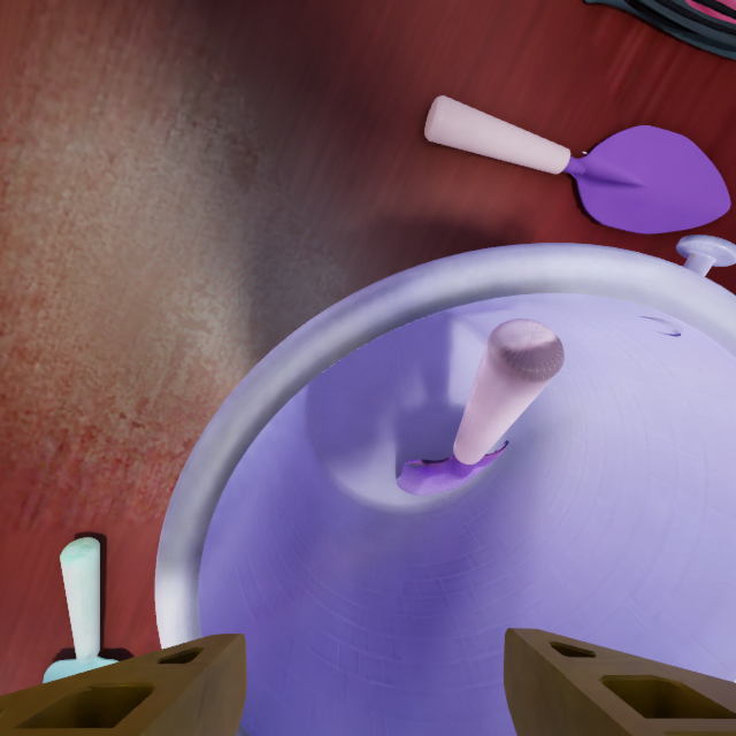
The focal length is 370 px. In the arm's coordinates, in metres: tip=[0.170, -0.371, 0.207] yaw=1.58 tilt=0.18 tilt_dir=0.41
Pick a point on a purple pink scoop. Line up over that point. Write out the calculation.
Purple pink scoop: at (506, 388)
Going straight down, the gripper lands at: (351, 385)
Offset right in the image ≈ 0.048 m
Offset up in the image ≈ 0.039 m
Image right, in the arm's axes = (cos(yaw), sin(yaw)) = (cos(1.58), sin(1.58)) = (-0.009, 1.000)
Image up, in the arm's axes = (-sin(yaw), cos(yaw)) = (-1.000, -0.009)
Move = offset right * image right + offset up * image up = 0.048 * (-0.009, 1.000) + 0.039 * (-1.000, -0.009) = (-0.039, 0.048) m
Target = tip + move = (0.170, -0.371) + (-0.039, 0.048) = (0.131, -0.323) m
Length of the move = sqrt((-0.039)^2 + 0.048^2) = 0.062 m
Lined up before the move (within 0.02 m)? 0.062 >= 0.02, so no
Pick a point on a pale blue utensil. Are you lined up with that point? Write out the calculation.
Pale blue utensil: at (86, 639)
Going straight down, the gripper lands at: (351, 385)
Offset right in the image ≈ -0.207 m
Offset up in the image ≈ -0.195 m
Image right, in the arm's axes = (cos(yaw), sin(yaw)) = (cos(1.58), sin(1.58)) = (-0.009, 1.000)
Image up, in the arm's axes = (-sin(yaw), cos(yaw)) = (-1.000, -0.009)
Move = offset right * image right + offset up * image up = -0.207 * (-0.009, 1.000) + (-0.195) * (-1.000, -0.009) = (0.197, -0.205) m
Target = tip + move = (0.170, -0.371) + (0.197, -0.205) = (0.367, -0.576) m
Length of the move = sqrt(0.197^2 + (-0.205)^2) = 0.284 m
Lined up (within 0.02 m)? 0.284 >= 0.02, so no
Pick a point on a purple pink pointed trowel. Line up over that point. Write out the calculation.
Purple pink pointed trowel: at (612, 182)
Going straight down, the gripper lands at: (351, 385)
Offset right in the image ≈ 0.181 m
Offset up in the image ≈ 0.140 m
Image right, in the arm's axes = (cos(yaw), sin(yaw)) = (cos(1.58), sin(1.58)) = (-0.009, 1.000)
Image up, in the arm's axes = (-sin(yaw), cos(yaw)) = (-1.000, -0.009)
Move = offset right * image right + offset up * image up = 0.181 * (-0.009, 1.000) + 0.140 * (-1.000, -0.009) = (-0.142, 0.180) m
Target = tip + move = (0.170, -0.371) + (-0.142, 0.180) = (0.028, -0.191) m
Length of the move = sqrt((-0.142)^2 + 0.180^2) = 0.229 m
Lined up before the move (within 0.02 m)? 0.229 >= 0.02, so no
